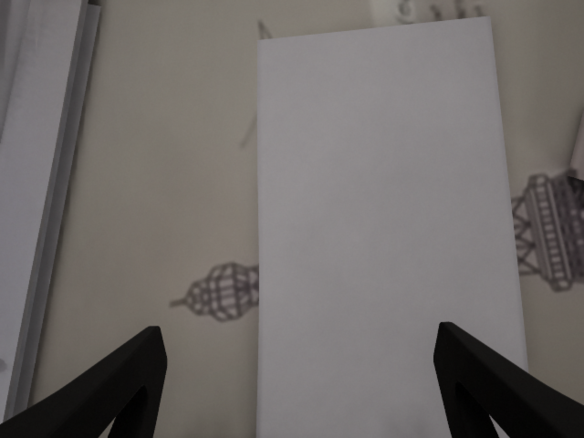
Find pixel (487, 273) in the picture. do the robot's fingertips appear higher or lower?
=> In the picture, the robot's fingertips appear lower than pixel (487, 273).
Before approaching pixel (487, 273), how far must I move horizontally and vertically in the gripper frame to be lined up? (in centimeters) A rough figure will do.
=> Go 8 cm right and 2 cm down.
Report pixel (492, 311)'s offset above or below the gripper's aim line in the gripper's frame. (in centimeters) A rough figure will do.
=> Move 3 cm down.
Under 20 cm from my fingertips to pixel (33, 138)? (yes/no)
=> yes
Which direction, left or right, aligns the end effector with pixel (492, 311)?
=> Looks like right.
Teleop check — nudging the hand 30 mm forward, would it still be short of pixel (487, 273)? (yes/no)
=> yes
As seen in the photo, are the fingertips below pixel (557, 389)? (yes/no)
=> No.
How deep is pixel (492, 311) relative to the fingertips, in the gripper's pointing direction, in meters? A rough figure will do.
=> Something like 0.05 m.
